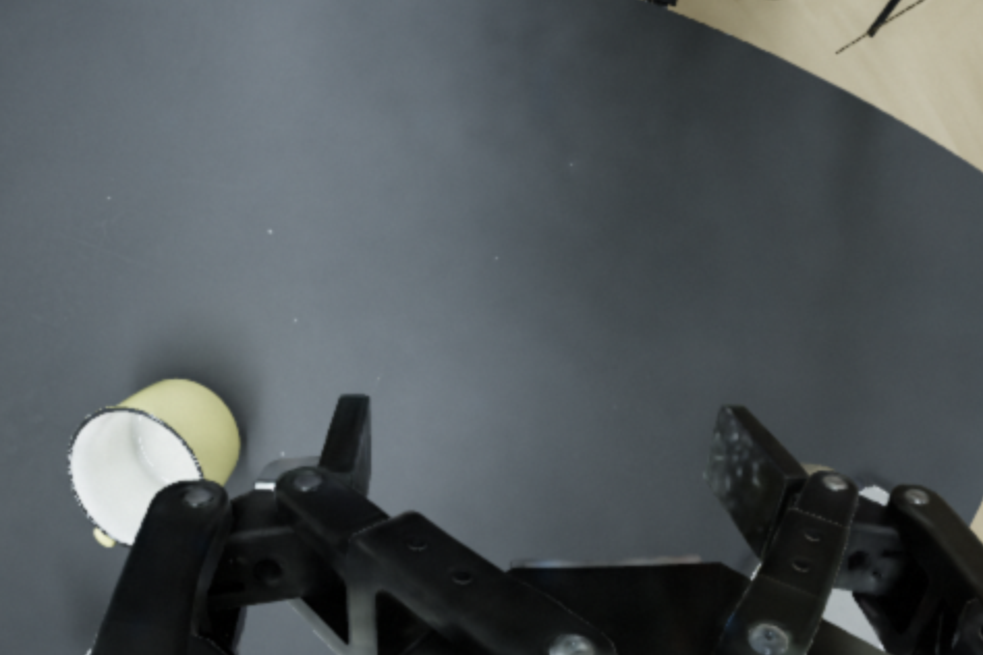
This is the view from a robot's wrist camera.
Lateral offset, tool tip to the spot at pixel (332, 326)?
=> left by 9.1 centimetres
After going 60 centimetres forward, am I still short of the spot at pixel (529, 187)?
=> no
How far in front of the tool tip does the spot at pixel (332, 326) sit along the approach axis, ignoring sideways offset?
=> 25.0 centimetres
Which one, up or down in the camera frame, makes the tool point straight at the spot at pixel (529, 187)?
=> up
